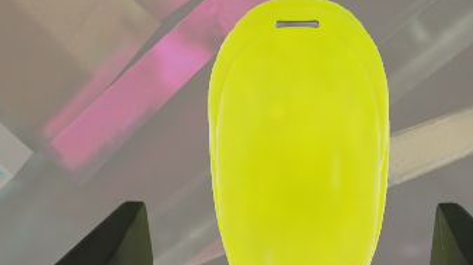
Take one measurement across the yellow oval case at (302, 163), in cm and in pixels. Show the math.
Actual size ≈ 3.1 cm
Opposite edges: (210, 163), (388, 163)
Size in pixels = 388 − 210 = 178 px
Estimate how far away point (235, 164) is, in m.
0.12
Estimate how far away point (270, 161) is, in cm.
12.0
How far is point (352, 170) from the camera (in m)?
0.12
